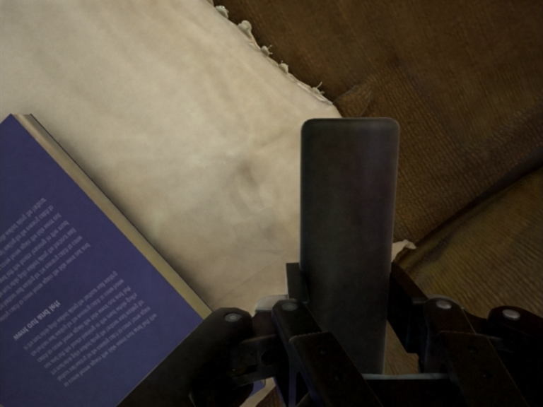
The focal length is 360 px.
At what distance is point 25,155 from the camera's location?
0.710ft

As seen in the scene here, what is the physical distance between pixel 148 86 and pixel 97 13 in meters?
0.068

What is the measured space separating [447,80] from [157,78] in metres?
0.295

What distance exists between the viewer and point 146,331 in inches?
9.54

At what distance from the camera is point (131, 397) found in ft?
0.265

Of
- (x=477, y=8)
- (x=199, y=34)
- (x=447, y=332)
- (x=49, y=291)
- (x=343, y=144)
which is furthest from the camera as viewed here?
(x=477, y=8)

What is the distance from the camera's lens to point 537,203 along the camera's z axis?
0.329 meters

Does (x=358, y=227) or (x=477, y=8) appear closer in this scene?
(x=358, y=227)

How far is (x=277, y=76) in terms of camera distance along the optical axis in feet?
0.981

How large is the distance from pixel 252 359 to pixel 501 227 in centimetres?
31.7

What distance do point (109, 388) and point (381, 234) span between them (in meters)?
0.223

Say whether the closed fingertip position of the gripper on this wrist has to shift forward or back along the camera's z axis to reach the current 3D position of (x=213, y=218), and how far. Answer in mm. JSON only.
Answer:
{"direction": "forward", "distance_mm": 78}

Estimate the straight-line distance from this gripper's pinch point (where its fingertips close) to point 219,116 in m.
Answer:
0.134

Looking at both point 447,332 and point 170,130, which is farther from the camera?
point 170,130

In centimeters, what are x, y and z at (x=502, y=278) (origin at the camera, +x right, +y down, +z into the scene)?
(18.9, 6.2, 29.8)

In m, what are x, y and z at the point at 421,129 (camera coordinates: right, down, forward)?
(0.156, -0.077, 0.379)

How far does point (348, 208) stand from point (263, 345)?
2.43 inches

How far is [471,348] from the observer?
0.300ft

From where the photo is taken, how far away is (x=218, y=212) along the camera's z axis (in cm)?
24.3

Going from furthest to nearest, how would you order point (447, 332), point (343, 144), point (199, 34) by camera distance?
point (199, 34) > point (343, 144) > point (447, 332)

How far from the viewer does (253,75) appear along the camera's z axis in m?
0.268

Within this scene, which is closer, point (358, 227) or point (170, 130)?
point (358, 227)

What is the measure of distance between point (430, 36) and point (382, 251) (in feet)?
1.017

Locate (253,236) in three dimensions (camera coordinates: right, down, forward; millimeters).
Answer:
(-12, 23, 251)

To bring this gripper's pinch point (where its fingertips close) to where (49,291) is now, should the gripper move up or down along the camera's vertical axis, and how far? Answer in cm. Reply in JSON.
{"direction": "down", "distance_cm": 2.1}

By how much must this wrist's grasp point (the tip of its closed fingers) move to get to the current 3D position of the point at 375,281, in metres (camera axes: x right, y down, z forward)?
(0.011, -0.004, -0.017)

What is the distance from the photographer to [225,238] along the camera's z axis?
0.823ft
